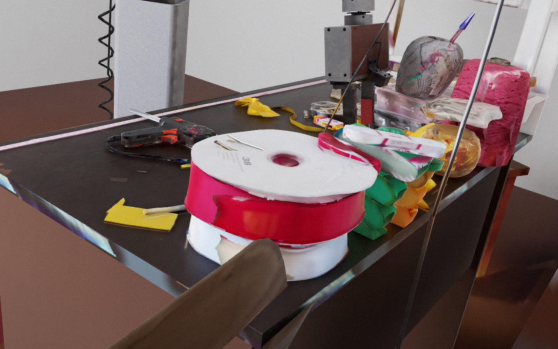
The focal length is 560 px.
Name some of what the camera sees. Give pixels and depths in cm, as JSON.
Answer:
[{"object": "thin yellow ribbon", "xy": [292, 118], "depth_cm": 100.6}, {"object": "black glue gun", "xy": [151, 135], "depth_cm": 79.3}, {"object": "red ribbon roll", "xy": [255, 182], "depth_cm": 50.0}, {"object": "grey yarn ball", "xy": [436, 67], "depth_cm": 93.0}]

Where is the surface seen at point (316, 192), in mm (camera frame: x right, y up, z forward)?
(33, -16, 497)

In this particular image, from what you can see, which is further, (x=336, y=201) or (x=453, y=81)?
(x=453, y=81)

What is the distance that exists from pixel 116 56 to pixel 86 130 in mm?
523

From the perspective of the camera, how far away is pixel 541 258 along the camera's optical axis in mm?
2238

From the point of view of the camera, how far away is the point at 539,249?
2.309 m

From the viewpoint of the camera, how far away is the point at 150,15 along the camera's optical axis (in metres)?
1.251

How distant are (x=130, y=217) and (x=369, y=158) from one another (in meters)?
0.265

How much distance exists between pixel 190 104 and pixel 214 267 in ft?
1.718

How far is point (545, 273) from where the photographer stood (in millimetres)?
2132

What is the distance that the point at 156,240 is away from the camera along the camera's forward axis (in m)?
0.571

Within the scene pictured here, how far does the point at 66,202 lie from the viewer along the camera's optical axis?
61.9cm

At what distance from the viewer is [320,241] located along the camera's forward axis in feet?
1.681

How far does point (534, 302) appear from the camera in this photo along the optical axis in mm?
1941

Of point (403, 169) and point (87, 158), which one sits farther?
point (87, 158)

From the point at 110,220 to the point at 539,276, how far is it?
193.6cm

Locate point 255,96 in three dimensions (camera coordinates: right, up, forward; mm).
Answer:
(-47, 155, 1113)

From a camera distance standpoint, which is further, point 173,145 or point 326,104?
point 326,104
